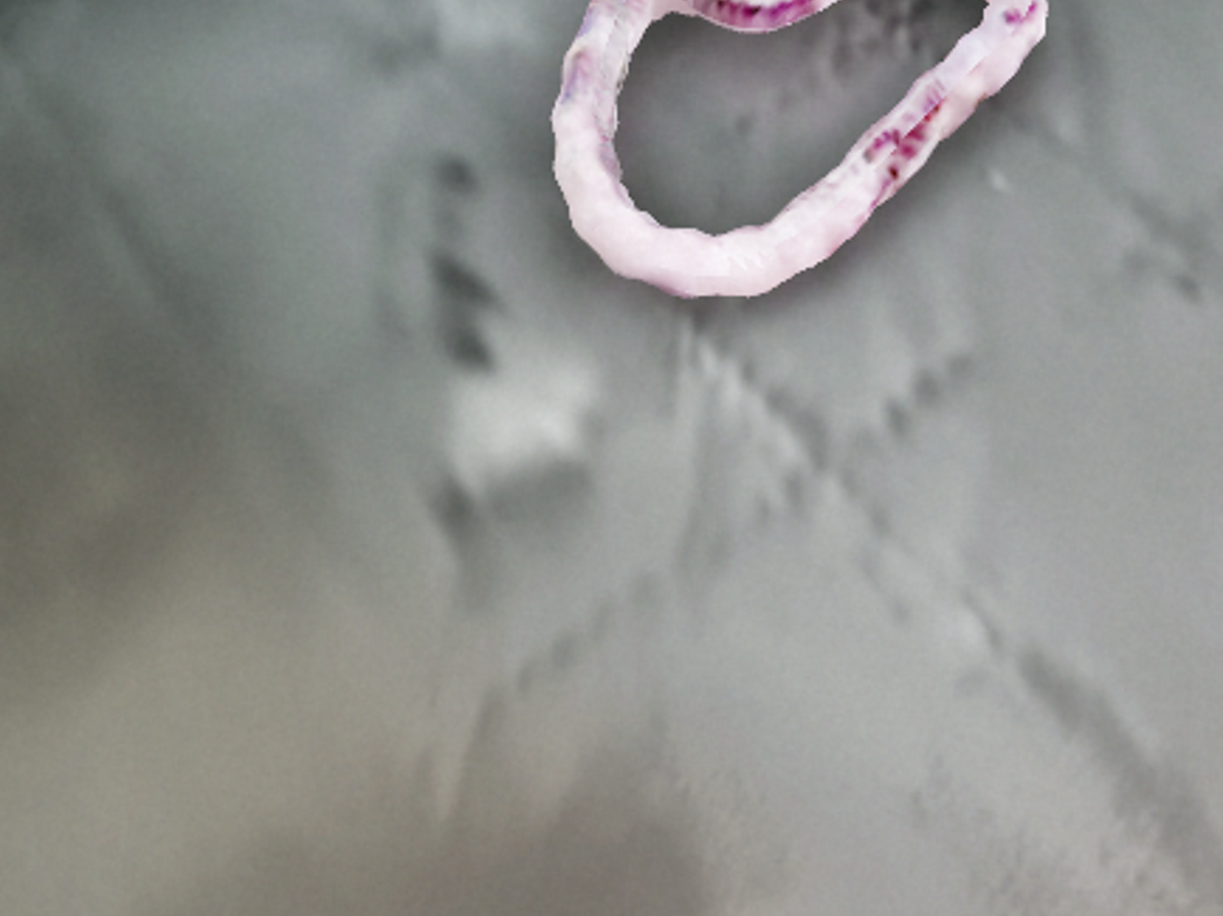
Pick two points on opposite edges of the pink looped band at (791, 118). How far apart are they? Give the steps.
Physical span ≈ 5.3 cm
Endpoints: (552, 118), (966, 118)
Span in pixels = 966 − 552 = 414 px
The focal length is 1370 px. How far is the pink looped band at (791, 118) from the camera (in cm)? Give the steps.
Depth = focal length × physical span ÷ span in pixels = 1370 × 5.3 ÷ 414 = 17.5 cm
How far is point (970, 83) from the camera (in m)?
0.176
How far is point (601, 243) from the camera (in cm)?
17.0
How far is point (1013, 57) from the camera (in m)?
0.177
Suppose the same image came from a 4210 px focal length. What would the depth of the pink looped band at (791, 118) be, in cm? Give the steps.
Depth = focal length × physical span ÷ span in pixels = 4210 × 5.3 ÷ 414 = 53.9 cm
